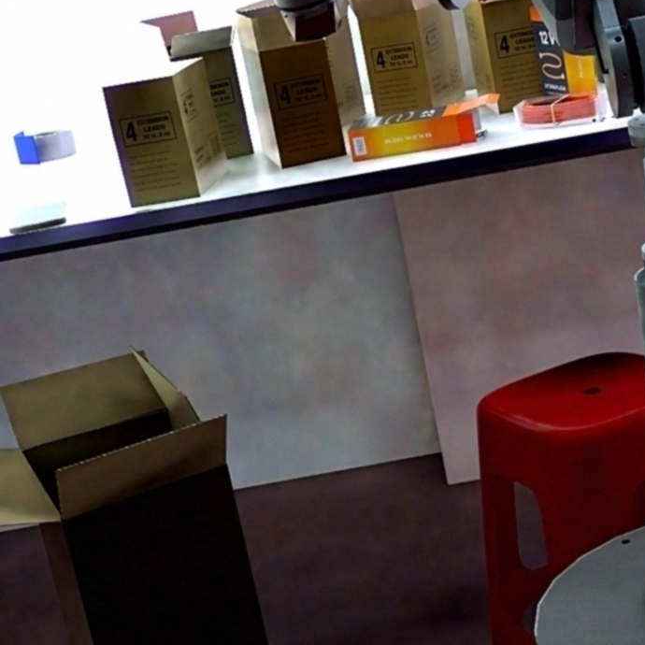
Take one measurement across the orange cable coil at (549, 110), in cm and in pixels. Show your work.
Physical size ≈ 15.2 cm
Opposite edges: (515, 115), (606, 104)
Size in the image = √((606 - 515)² + (115 - 104)²) = 92 px
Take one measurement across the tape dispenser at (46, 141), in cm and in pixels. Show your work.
Physical size ≈ 11.9 cm
Opposite edges: (16, 149), (73, 135)
Size in the image = √((73 - 16)² + (149 - 135)²) = 59 px
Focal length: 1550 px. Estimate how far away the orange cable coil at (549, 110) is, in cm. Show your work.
Distance = focal length · physical size / size in the image = 1550 · 15.2 / 92 = 256.1 cm
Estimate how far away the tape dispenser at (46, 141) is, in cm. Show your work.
Distance = focal length · physical size / size in the image = 1550 · 11.9 / 59 = 312.6 cm
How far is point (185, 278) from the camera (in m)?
3.399
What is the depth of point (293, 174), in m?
2.523
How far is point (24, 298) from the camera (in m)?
3.391
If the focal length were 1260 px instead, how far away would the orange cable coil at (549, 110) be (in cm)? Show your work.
Distance = focal length · physical size / size in the image = 1260 · 15.2 / 92 = 208.2 cm
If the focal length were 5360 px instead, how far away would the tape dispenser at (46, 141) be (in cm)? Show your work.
Distance = focal length · physical size / size in the image = 5360 · 11.9 / 59 = 1081.1 cm
